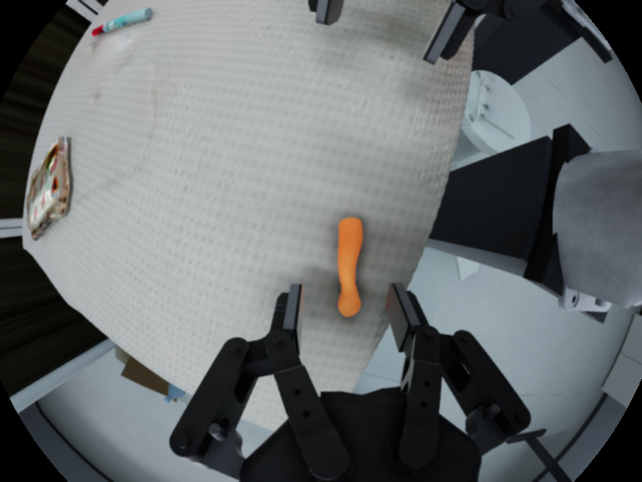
- Distance of the shiny package @ (53, 207) from the lens? In meters, please.
- It's roughly 0.16 metres from the lens.
- Which is farther from the spot the photo was taken from, point (287, 223) or point (290, 315)?
- Point (287, 223), it's more distant.
- Depth of point (163, 39) from the viewer? In meters, please.
- Maybe 0.16 metres.
- What's the camera's distance to point (264, 27)? In meters, please.
- I'd estimate 0.16 metres.
